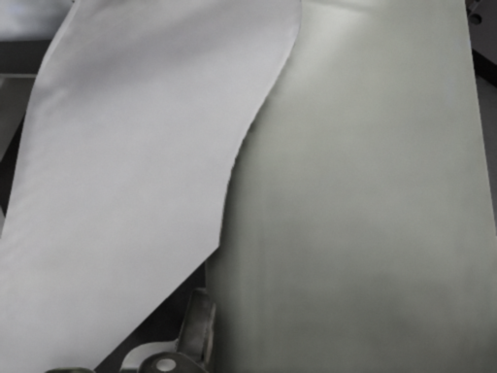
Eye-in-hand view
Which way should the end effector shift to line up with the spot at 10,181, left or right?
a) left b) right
a) left

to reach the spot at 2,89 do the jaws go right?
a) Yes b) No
b) No

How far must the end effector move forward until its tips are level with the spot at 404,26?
0.3 in

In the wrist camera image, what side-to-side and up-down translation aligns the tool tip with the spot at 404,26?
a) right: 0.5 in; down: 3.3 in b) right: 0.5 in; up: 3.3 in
b) right: 0.5 in; up: 3.3 in

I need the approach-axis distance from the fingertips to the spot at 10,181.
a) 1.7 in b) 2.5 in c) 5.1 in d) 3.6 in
b) 2.5 in

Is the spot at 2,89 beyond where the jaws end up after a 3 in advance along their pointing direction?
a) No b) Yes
a) No

